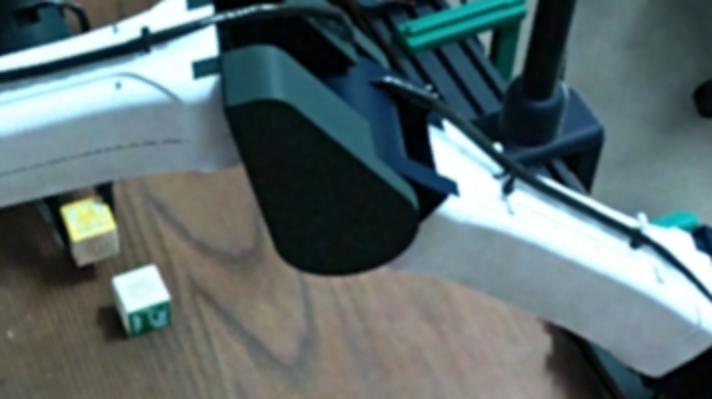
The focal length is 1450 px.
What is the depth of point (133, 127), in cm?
59.3
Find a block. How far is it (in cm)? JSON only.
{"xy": [89, 231], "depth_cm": 95.5}
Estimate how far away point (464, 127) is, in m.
0.649
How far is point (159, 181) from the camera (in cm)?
104.3
